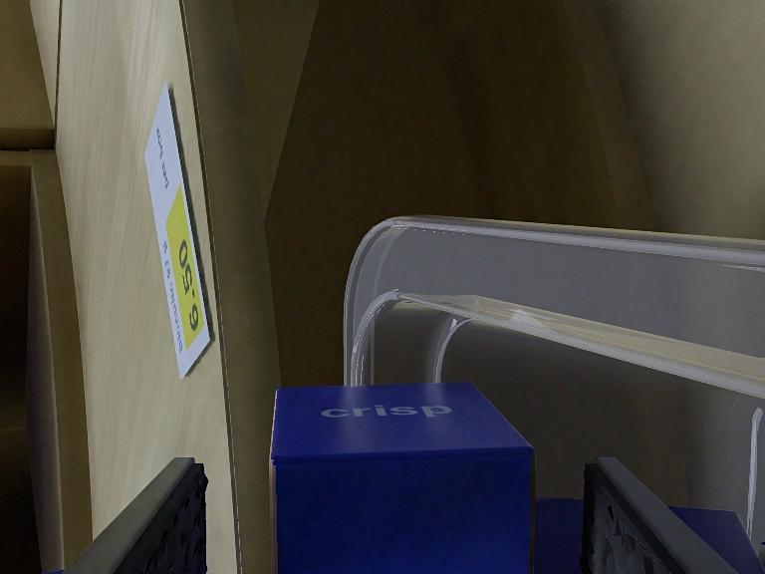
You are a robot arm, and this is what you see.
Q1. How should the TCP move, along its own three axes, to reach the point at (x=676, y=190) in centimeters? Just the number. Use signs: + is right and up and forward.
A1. [9.2, 6.4, 11.5]

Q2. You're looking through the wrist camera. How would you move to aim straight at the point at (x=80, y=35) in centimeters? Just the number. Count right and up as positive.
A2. [-14.2, 13.6]

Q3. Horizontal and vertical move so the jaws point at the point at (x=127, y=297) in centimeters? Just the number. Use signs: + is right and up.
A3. [-9.9, 2.4]

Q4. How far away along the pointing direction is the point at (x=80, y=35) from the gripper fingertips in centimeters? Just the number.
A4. 24.4

